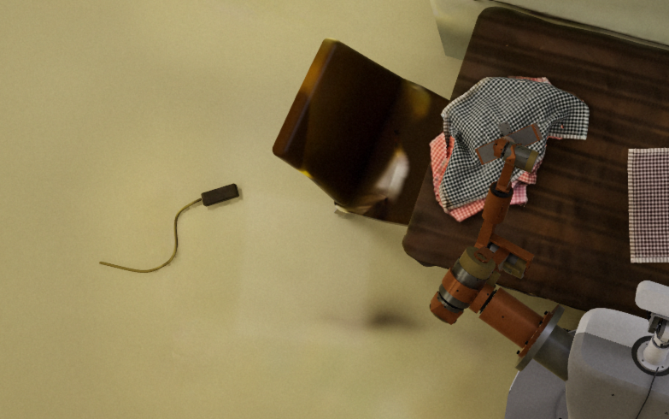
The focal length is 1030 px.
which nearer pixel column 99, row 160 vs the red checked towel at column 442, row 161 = red checked towel at column 442, row 161
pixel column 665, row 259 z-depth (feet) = 8.7
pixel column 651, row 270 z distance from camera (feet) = 8.7
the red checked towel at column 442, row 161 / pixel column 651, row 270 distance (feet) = 2.0
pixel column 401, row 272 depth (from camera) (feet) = 11.5
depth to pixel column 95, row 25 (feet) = 12.7
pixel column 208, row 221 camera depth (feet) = 12.0
